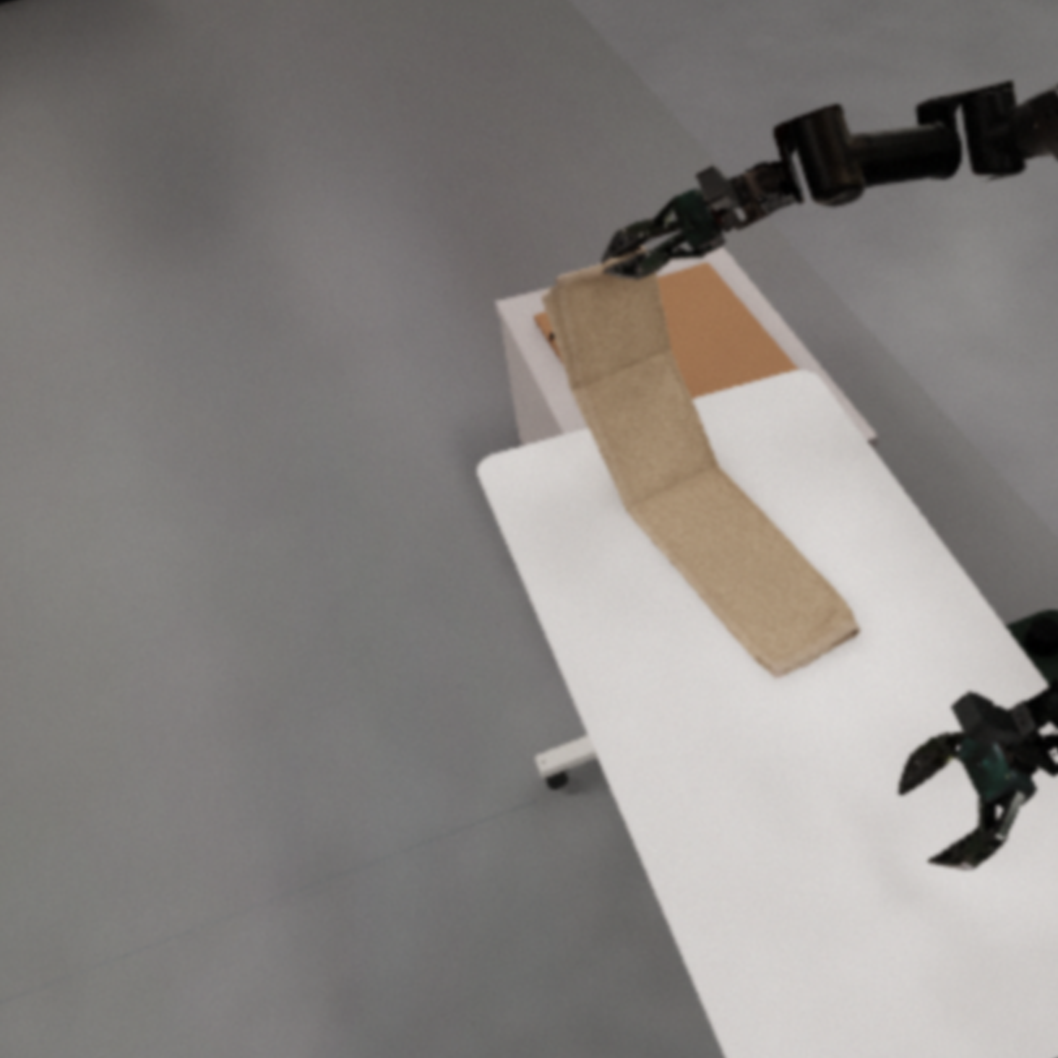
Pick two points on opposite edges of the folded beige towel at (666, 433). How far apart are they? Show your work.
Actual span ≈ 65.4 cm
Edges: (574, 271), (799, 667)
Span in pixels = √((799 − 574)² + (667 − 271)²) = 455 px
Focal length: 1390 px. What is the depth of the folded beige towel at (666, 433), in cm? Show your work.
Depth = focal length × actual span ÷ span in pixels = 1390 × 65.4 ÷ 455 = 199.8 cm
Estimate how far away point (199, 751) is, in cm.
281.8
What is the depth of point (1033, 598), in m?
3.02
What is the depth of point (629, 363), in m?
2.13
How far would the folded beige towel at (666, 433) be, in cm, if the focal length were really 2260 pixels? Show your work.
Depth = focal length × actual span ÷ span in pixels = 2260 × 65.4 ÷ 455 = 324.8 cm
